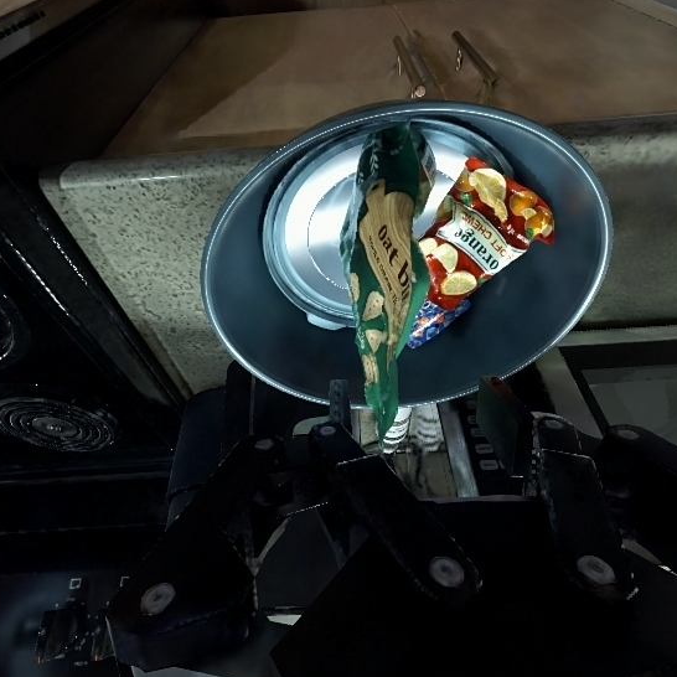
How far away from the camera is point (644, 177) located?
362 mm

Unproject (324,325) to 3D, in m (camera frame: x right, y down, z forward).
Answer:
(-0.014, -0.014, 0.423)

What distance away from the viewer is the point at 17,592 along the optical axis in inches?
22.44

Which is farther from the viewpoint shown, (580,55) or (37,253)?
(580,55)

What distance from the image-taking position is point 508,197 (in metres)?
0.30

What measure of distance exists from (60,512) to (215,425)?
345mm

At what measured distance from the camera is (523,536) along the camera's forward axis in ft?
0.27

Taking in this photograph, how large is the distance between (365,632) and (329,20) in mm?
991

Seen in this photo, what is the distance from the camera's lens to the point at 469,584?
65mm

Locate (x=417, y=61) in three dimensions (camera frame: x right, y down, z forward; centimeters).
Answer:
(11.9, -41.3, 58.6)

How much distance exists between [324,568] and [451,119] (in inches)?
17.38

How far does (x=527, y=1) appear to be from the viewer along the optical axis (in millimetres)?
781

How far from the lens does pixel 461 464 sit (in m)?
0.39

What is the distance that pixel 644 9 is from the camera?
690 mm

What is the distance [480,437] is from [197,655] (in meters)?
0.38

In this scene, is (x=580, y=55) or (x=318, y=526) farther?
(x=580, y=55)

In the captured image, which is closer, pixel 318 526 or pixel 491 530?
pixel 491 530

